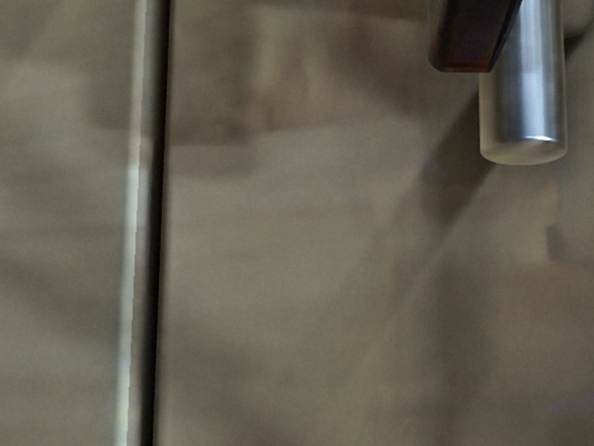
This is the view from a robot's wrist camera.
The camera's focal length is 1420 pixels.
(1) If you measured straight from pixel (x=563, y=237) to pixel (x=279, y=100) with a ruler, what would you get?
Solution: 2.2in
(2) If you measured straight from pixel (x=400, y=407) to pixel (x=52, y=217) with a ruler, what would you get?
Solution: 3.0in
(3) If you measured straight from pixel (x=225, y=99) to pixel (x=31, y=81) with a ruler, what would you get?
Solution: 1.6in
